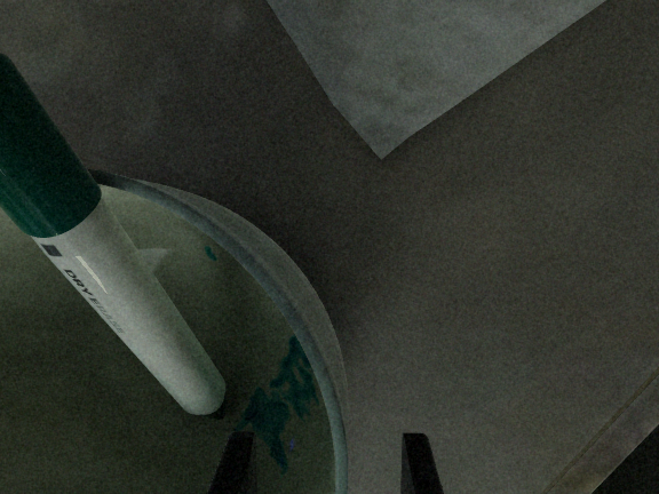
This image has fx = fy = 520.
Query: Next, the distance between the spot at (189, 397) and the white marker near (166, 340). [centimetres] No need to be exact.
Result: 3
Query: The white marker near (166, 340) — depth (centimetres)? No need to be exact.
Result: 16
Query: Which of the spot at (46, 69) and the spot at (189, 397) is at the front, depth-wise?
Result: spot at (189, 397)
Query: I need the actual distance from the spot at (46, 69) to the spot at (197, 106), not the on-screen one. [centimetres] No need to be exact.
Result: 7
Query: how far away is the spot at (197, 106) from the camera in this shot
[centimetres] No need to be exact.
Result: 20
Query: Tell me the distance from the viewpoint to the spot at (373, 478). [centimetres] No need to be exact.
Result: 21
